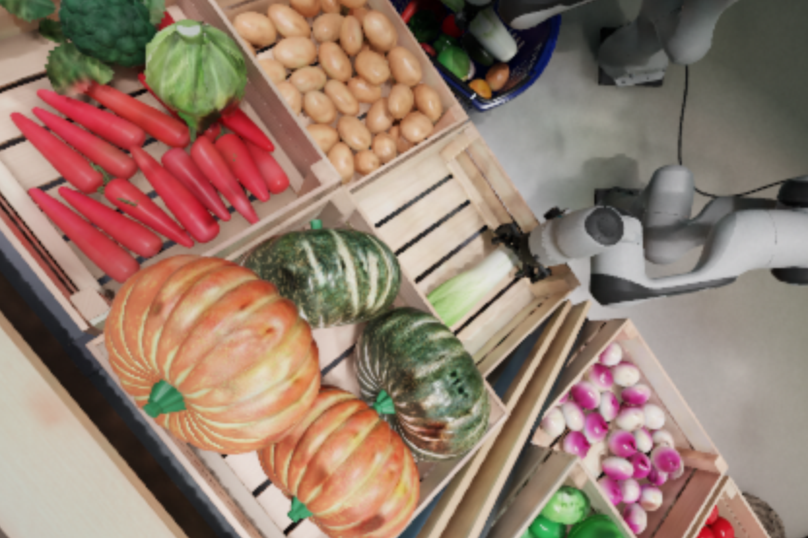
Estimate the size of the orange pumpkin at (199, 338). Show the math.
Actual size ≈ 21.8 cm
Edge pixels: (135, 274), (292, 430)
Size in the image = √((292 − 135)² + (430 − 274)²) = 221 px
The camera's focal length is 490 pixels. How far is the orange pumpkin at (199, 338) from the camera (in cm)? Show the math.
Distance = focal length × actual size ÷ size in the image = 490 × 21.8 ÷ 221 = 48.3 cm
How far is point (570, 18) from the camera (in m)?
1.56
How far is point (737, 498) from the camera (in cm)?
118.3
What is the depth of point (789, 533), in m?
1.76
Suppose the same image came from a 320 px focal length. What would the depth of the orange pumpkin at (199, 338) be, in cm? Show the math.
Distance = focal length × actual size ÷ size in the image = 320 × 21.8 ÷ 221 = 31.6 cm
